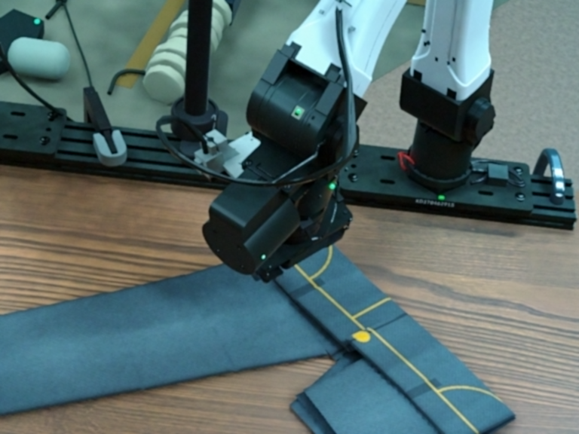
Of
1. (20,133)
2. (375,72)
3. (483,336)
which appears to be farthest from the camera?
(375,72)

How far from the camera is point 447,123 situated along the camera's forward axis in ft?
4.105

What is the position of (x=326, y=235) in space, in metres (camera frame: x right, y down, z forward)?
(0.033, 0.017, 1.166)

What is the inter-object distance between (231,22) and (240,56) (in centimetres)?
9.7

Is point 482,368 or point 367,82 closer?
point 367,82

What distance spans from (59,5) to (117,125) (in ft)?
1.293

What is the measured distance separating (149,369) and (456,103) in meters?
0.377

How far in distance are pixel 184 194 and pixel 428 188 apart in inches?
9.97

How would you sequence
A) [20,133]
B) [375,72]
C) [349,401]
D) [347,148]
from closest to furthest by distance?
[347,148]
[349,401]
[20,133]
[375,72]

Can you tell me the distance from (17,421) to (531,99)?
1794mm

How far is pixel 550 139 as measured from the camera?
2.628 meters

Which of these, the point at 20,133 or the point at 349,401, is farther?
the point at 20,133

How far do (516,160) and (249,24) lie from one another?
655mm

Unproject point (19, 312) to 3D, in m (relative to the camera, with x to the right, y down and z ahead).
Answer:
(-0.252, 0.089, 1.213)

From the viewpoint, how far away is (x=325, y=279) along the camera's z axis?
1.272 m

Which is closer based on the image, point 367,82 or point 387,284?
point 367,82

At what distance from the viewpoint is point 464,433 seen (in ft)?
3.756

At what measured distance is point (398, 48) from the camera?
2.792 m

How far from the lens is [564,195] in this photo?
4.473 feet

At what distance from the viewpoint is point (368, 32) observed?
1.006 m

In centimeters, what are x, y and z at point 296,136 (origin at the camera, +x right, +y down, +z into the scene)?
(0.6, -6.2, 101.1)

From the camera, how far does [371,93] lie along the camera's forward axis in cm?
267.7

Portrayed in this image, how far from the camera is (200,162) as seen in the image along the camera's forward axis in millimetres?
1172
